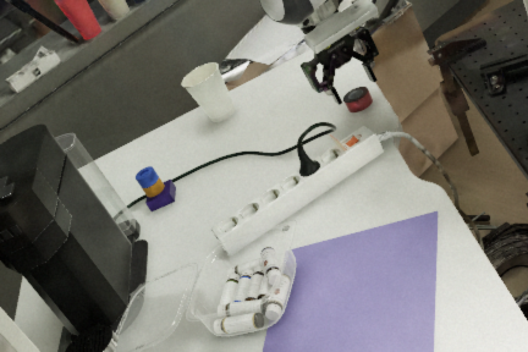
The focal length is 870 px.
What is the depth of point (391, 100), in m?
2.583
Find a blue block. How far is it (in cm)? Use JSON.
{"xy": [146, 176], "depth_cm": 168.0}
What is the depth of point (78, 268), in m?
1.376
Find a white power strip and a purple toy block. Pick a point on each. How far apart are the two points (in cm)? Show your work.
White power strip: at (242, 221), depth: about 145.3 cm
Purple toy block: at (170, 187), depth: about 171.0 cm
Gap in the image plane: about 17.1 cm
Depth gap = 171.0 - 145.3 = 25.7 cm
Total distance = sqrt(gap in the image plane^2 + depth gap^2) = sqrt(17.1^2 + 25.7^2) = 30.9 cm
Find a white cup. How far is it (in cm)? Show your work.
Position in the image: (213, 98)
Edge pixels: (194, 68), (232, 113)
Size in pixels = sqrt((232 - 194)^2 + (113 - 68)^2) = 59 px
Actual size: about 13.0 cm
Distance = focal length * actual size / size in pixels = 870 * 13.0 / 59 = 191.7 cm
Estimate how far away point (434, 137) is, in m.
2.753
